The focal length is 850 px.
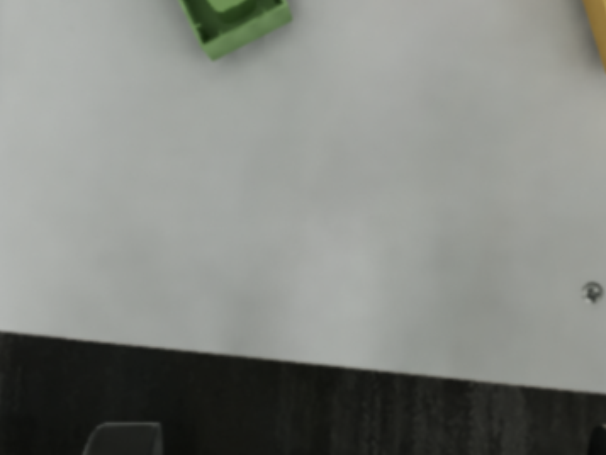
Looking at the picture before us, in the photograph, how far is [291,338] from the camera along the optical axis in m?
0.30

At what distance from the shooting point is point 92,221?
12.01 inches

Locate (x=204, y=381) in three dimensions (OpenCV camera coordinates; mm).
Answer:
(-133, 207, 1148)

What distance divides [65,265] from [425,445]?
35.30 inches

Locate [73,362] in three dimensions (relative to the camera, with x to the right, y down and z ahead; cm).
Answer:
(-31.5, 18.5, 116.1)

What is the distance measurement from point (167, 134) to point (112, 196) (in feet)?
0.10

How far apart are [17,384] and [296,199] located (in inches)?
38.49

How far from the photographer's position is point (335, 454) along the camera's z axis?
1.13 meters

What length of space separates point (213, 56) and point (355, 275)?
0.296 feet

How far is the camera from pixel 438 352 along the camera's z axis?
0.966 ft

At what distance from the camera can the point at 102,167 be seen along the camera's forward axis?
1.002 feet

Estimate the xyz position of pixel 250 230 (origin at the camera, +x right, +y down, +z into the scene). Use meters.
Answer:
(-0.019, 0.001, 0.301)

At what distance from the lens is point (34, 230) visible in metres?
0.31

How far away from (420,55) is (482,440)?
908mm

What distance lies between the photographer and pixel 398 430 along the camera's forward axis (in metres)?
1.13

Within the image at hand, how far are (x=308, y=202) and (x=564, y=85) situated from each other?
0.313ft

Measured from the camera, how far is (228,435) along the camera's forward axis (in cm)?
114.3

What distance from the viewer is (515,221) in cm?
29.4
